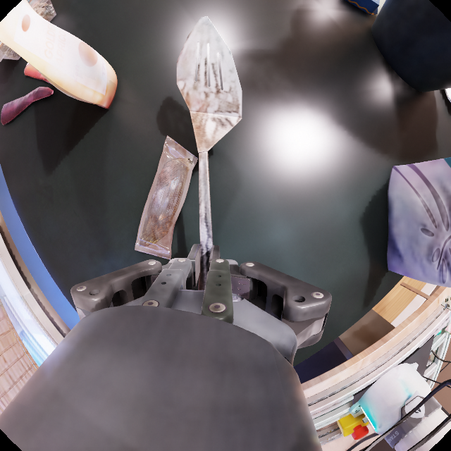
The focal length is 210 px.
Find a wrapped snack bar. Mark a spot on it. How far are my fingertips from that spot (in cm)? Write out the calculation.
Where the fingertips would meet: pixel (206, 256), depth ≈ 17.5 cm
Wrapped snack bar: pixel (176, 168), depth ≈ 20.6 cm
Forward = object depth - fingertip depth = 20.6 - 17.5 = 3.1 cm
Right of the fingertips ≈ -3.5 cm
Down from the fingertips ≈ -8.6 cm
Total distance = sqrt(forward^2 + right^2 + down^2) = sqrt(3.1^2 + (-3.5)^2 + (-8.6)^2) = 9.8 cm
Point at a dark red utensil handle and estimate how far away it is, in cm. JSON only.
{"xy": [27, 100], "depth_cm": 19.1}
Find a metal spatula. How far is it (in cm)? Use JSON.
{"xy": [217, 110], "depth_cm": 16.1}
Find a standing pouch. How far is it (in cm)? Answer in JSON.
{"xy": [79, 62], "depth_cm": 12.8}
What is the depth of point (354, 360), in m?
0.29
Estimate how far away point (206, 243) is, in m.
0.16
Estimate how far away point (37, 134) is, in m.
0.21
